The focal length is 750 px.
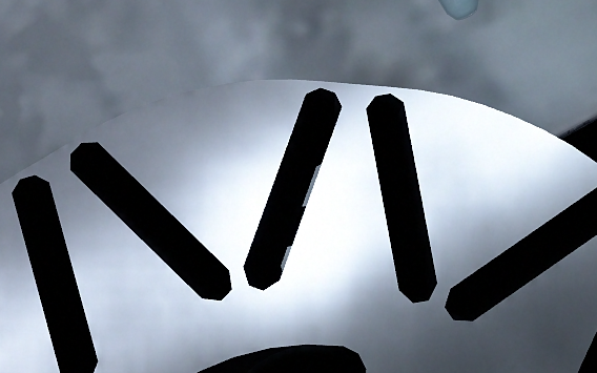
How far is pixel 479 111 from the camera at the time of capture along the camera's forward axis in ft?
0.178

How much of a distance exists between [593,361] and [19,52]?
215 millimetres

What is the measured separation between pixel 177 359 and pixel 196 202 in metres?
0.011

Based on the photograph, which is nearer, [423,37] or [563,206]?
[563,206]

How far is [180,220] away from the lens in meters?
0.054

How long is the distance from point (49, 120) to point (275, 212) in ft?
0.605

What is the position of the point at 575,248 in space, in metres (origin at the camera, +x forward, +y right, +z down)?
(0.053, 0.020, 0.004)

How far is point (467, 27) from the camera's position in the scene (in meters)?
0.221

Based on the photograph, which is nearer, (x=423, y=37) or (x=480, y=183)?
(x=480, y=183)

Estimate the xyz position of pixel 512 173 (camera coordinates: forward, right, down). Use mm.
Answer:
(54, 15, -1)

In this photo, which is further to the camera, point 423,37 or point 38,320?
point 423,37

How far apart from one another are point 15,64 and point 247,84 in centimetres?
20.0

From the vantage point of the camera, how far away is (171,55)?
0.230 m

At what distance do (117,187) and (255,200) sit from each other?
0.018m

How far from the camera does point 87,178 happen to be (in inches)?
2.29

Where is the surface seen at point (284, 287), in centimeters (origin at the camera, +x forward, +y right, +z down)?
(5.3, -0.1, 0.7)

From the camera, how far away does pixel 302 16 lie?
8.93 inches

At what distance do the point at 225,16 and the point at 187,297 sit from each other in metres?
0.186

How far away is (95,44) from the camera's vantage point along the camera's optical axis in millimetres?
233

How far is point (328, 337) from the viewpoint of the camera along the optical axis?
0.053m

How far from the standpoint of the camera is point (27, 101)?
0.233m
